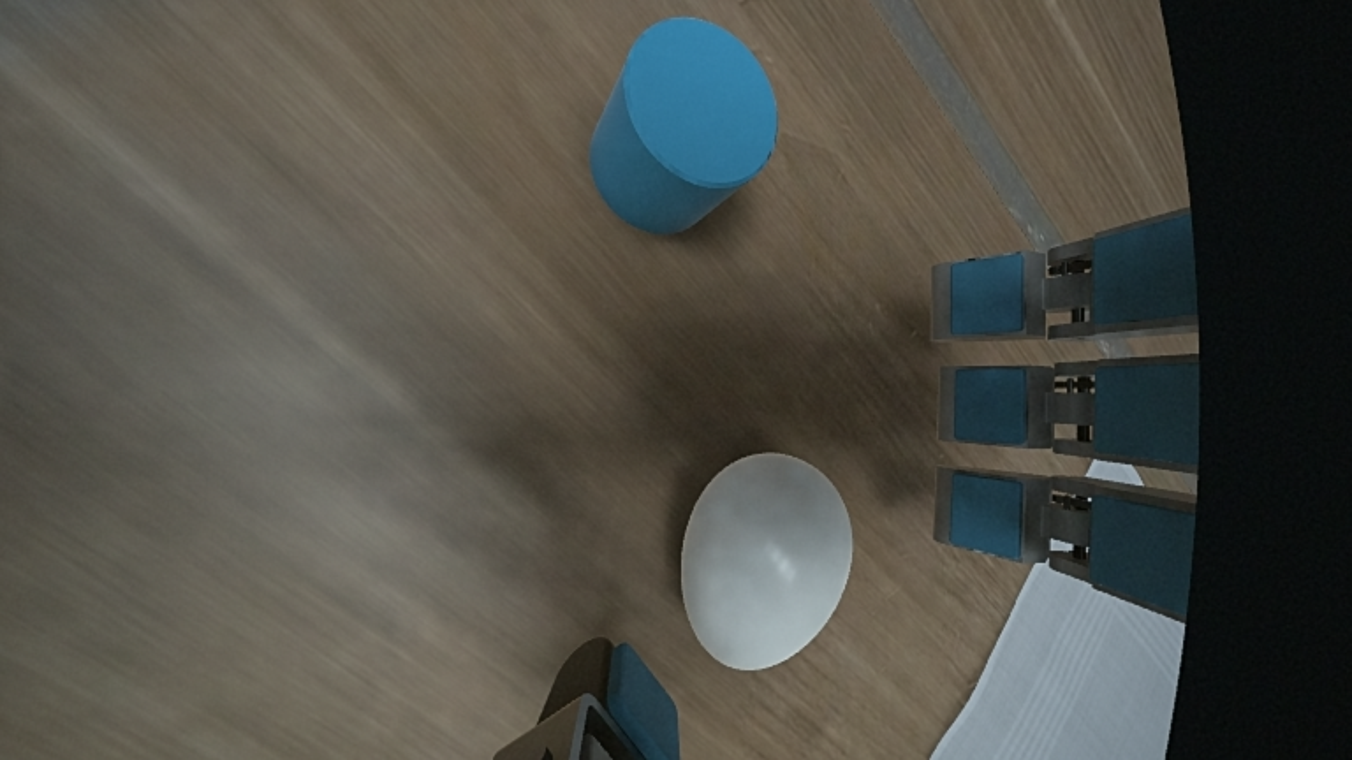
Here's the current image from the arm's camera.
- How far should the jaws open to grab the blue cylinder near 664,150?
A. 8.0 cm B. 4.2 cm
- B
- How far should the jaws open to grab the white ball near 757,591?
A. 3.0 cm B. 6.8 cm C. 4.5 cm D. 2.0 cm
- C
